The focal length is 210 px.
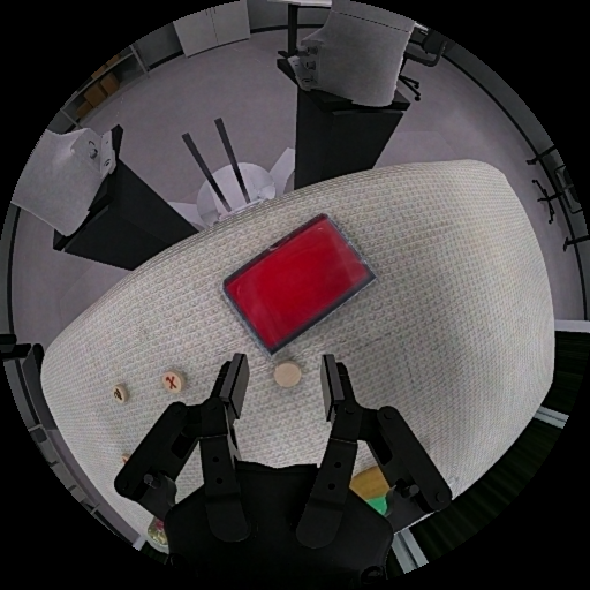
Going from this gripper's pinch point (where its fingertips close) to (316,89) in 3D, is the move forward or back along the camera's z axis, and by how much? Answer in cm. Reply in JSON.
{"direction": "forward", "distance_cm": 7.2}

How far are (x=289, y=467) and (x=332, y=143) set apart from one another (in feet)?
1.308

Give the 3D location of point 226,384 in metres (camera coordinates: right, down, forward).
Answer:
(-0.036, 0.047, 0.098)

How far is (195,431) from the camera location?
80 millimetres

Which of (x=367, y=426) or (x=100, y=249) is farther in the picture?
(x=100, y=249)

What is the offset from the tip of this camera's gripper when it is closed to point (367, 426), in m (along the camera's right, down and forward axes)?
(0.040, 0.014, -0.046)

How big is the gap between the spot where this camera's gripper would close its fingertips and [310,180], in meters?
0.462

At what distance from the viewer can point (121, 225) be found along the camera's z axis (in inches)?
9.75

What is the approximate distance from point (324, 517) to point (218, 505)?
0.109 ft

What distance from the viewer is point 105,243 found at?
25.8 cm

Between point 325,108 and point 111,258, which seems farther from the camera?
point 111,258

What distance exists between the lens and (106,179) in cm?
18.1

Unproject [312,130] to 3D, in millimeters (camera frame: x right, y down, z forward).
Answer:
(34, -309, 302)

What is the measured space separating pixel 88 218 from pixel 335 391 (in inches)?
15.51

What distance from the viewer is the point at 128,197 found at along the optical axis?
256mm

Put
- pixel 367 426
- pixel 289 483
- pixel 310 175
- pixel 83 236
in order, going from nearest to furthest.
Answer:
pixel 289 483 < pixel 367 426 < pixel 83 236 < pixel 310 175

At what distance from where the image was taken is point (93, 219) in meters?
0.197

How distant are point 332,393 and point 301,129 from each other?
0.474 m

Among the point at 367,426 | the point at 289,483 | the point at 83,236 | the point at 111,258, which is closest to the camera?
the point at 289,483

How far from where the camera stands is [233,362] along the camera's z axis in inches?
4.47

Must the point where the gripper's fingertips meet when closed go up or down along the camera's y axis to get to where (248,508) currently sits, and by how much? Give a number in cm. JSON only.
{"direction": "down", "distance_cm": 2.7}

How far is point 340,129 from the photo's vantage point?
25.0cm

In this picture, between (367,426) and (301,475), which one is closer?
(301,475)

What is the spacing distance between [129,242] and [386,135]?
0.535 metres

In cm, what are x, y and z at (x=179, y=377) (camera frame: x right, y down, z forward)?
(-11.7, 8.3, 17.5)

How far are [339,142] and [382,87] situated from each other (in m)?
0.129

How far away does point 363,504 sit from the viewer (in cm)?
4.3
